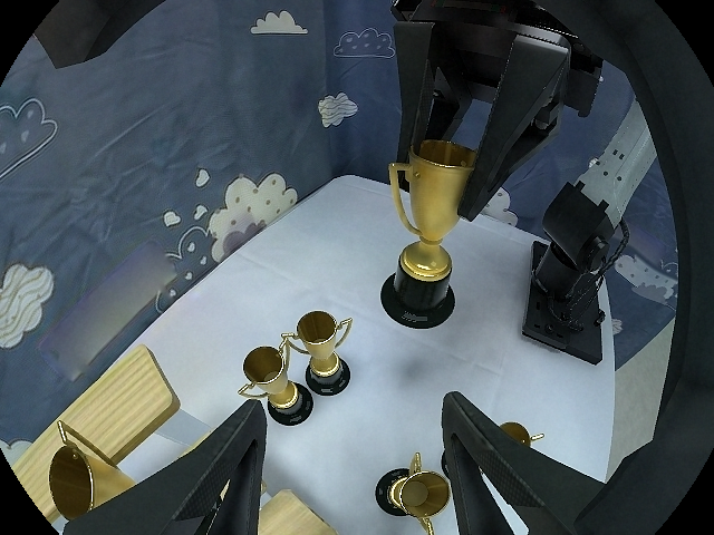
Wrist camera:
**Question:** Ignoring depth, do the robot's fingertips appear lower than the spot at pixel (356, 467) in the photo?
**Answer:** No

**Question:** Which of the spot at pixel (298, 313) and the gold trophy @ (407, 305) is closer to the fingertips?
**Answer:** The gold trophy @ (407, 305)

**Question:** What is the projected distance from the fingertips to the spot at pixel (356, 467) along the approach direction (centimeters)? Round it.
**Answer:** About 5 cm

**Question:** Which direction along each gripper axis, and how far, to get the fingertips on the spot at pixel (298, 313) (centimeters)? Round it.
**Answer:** Left: 6 cm, down: 10 cm, forward: 22 cm

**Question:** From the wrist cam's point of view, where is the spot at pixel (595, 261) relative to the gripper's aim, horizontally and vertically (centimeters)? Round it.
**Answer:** Right: 27 cm, up: 0 cm

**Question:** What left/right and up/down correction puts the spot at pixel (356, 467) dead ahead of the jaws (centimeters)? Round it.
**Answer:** Right: 0 cm, down: 16 cm

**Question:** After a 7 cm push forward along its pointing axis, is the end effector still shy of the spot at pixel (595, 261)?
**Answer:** Yes

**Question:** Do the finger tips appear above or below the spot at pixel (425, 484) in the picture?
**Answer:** Above

